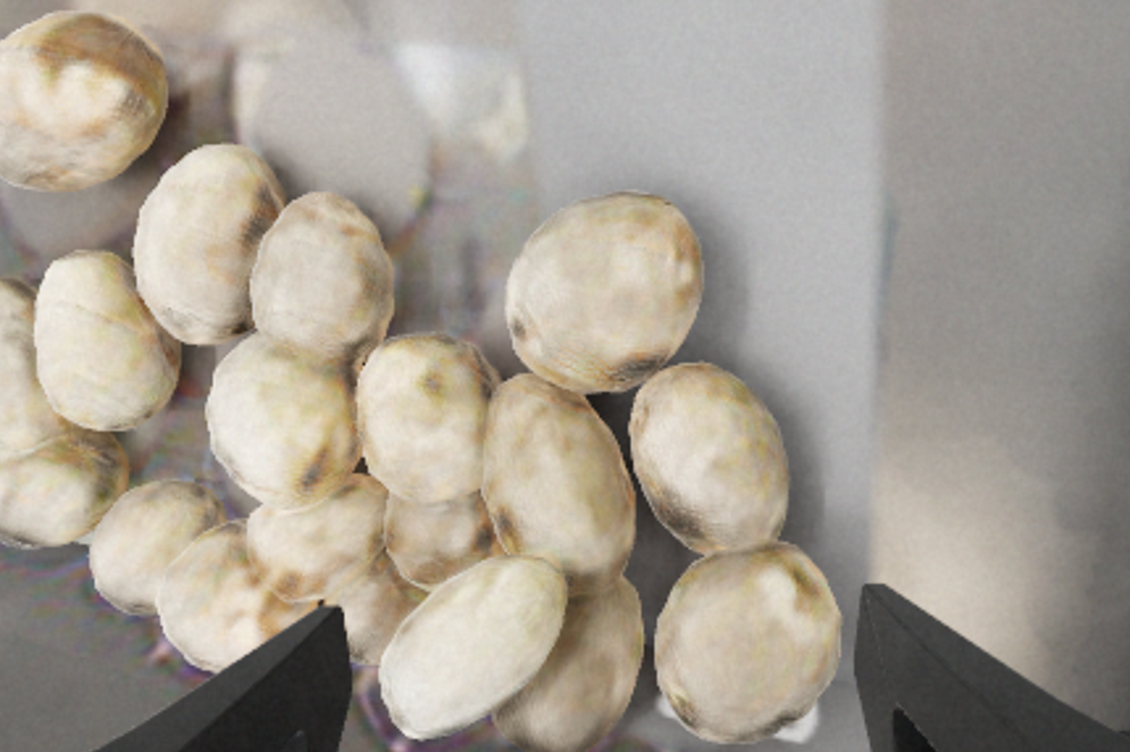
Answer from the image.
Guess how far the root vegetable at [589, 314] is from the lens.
~7.3 inches
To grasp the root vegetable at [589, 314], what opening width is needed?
~1.9 inches
